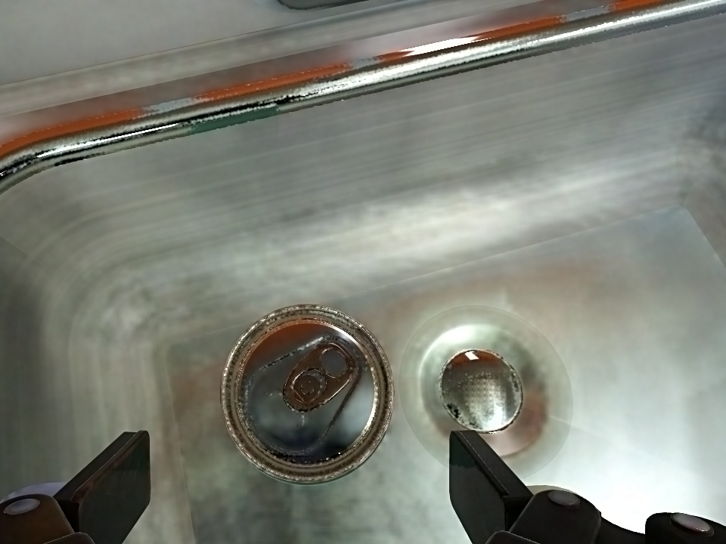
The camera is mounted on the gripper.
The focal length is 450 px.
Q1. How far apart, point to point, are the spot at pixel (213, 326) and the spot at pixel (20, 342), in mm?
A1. 91 mm

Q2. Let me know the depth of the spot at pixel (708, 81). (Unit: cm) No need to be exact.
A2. 26 cm

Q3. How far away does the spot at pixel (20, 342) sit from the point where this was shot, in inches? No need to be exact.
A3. 7 in

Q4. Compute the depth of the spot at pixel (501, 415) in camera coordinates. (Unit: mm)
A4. 251 mm

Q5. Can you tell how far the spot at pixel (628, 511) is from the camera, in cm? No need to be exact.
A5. 23 cm

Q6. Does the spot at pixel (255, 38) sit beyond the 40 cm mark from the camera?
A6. no

